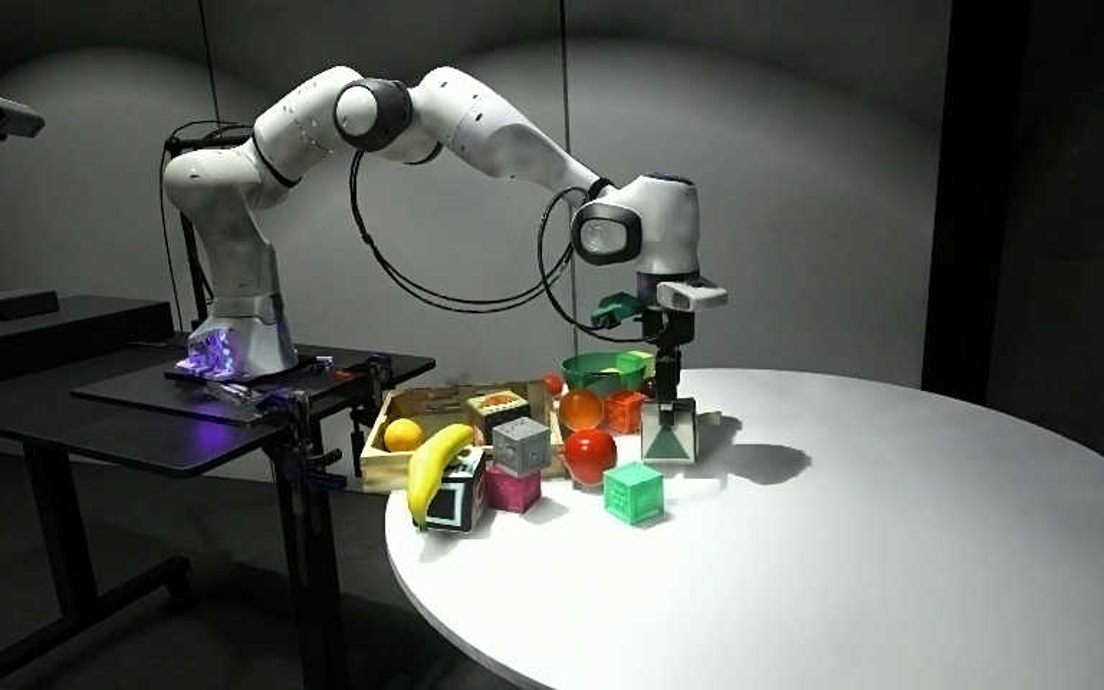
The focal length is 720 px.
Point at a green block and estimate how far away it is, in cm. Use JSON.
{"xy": [624, 493], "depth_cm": 88.4}
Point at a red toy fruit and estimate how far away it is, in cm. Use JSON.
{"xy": [582, 454], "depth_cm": 96.0}
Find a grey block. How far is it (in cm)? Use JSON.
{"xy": [526, 437], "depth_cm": 89.2}
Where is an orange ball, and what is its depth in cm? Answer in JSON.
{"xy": [581, 404], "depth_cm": 115.2}
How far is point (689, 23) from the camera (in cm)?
193.1
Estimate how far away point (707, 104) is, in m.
1.97
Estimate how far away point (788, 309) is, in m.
2.04
